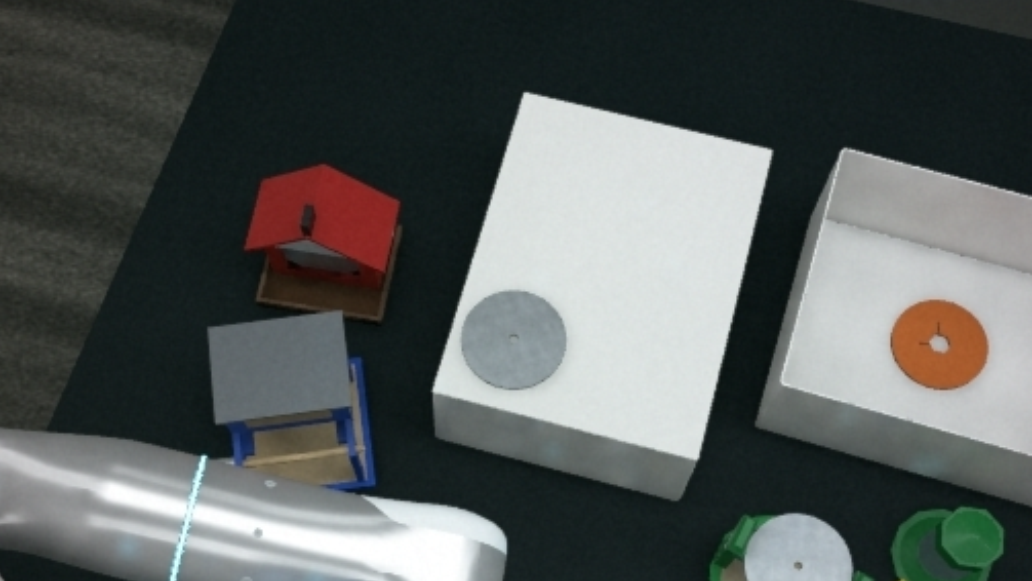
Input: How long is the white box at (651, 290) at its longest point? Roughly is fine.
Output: 0.4 metres
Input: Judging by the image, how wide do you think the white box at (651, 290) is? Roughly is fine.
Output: 0.3 metres
